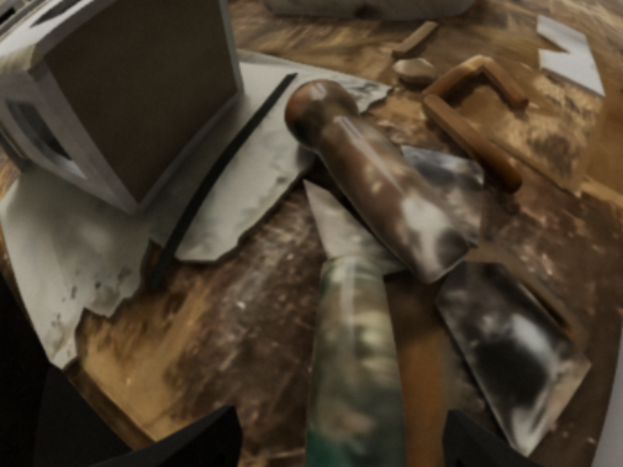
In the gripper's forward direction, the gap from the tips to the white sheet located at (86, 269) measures 2.0 in.
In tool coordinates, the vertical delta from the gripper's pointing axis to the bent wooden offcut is 5.4 in up.
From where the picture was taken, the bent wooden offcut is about 6.6 in away.
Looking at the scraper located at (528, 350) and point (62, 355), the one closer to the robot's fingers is the scraper located at (528, 350).
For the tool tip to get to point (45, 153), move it 7.2 in left, 3.9 in up and 2.6 in forward.
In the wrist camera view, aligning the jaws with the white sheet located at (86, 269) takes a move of 5.4 in left and 1.2 in up.
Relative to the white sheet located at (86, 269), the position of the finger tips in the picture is lower.
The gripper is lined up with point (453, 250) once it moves 1.4 in right and 1.7 in up.
